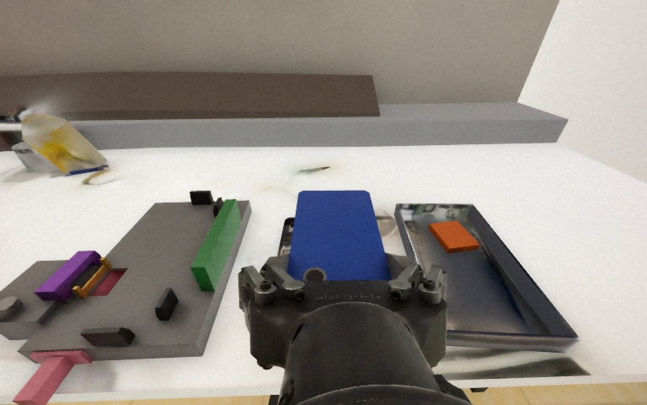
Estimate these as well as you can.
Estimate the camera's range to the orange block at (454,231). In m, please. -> Roughly 0.296 m from the viewpoint.
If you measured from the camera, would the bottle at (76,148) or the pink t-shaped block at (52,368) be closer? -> The pink t-shaped block is in front.
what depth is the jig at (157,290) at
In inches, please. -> The depth is 8.6 in.
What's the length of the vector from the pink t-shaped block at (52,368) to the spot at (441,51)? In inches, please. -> approx 31.0 in
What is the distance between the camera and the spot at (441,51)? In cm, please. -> 58.6 cm or so.
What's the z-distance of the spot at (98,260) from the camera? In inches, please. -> Around 9.3 in.
